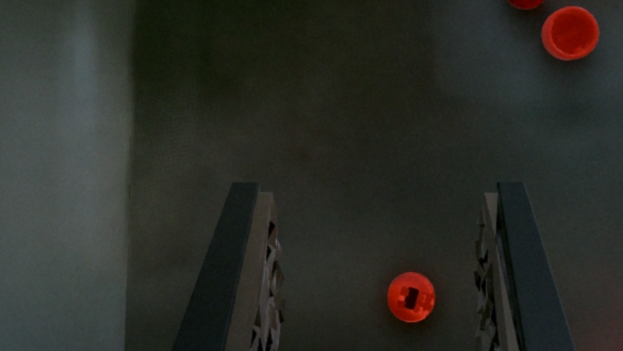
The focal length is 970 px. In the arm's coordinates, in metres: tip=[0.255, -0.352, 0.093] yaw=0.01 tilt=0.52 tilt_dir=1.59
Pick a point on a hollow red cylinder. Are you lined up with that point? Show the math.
Hollow red cylinder: at (572, 33)
Spot straight below the gripper: (389, 180)
Offset right in the image ~ 0.051 m
Offset up in the image ~ 0.041 m
Image right, in the arm's axes = (cos(yaw), sin(yaw)) = (cos(0.01), sin(0.01)) = (1.000, 0.010)
Image up, in the arm's axes = (-sin(yaw), cos(yaw)) = (-0.010, 1.000)
Move = offset right * image right + offset up * image up = 0.051 * (1.000, 0.010) + 0.041 * (-0.010, 1.000) = (0.051, 0.042) m
New position = tip + move = (0.255, -0.352) + (0.051, 0.042) = (0.306, -0.310) m
Distance to move = sqrt(0.051**2 + 0.042**2) = 0.066 m
Lined up (within 0.02 m)? 0.066 >= 0.02, so no
